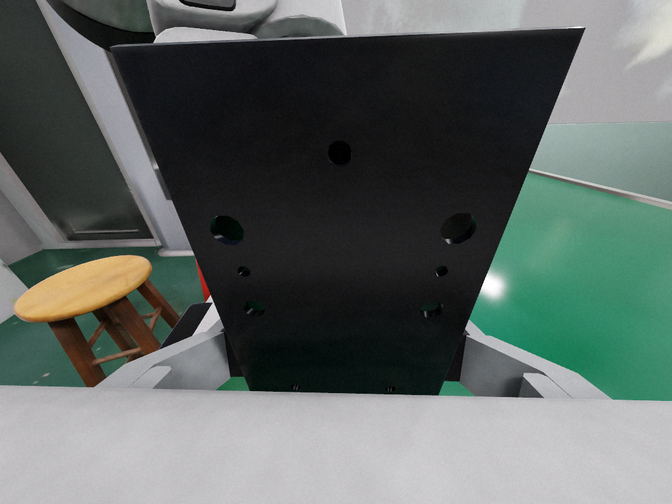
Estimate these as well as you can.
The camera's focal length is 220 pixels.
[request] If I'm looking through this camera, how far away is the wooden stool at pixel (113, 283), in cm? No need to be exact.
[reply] Approx. 65 cm.
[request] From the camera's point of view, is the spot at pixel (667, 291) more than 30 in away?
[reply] Nope.
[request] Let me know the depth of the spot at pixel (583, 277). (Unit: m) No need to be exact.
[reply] Approx. 0.43 m.
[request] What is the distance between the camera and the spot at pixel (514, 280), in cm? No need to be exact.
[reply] Approx. 43 cm.
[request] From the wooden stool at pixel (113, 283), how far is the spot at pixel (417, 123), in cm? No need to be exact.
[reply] Approx. 92 cm.
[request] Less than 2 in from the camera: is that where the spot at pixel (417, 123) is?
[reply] Yep.
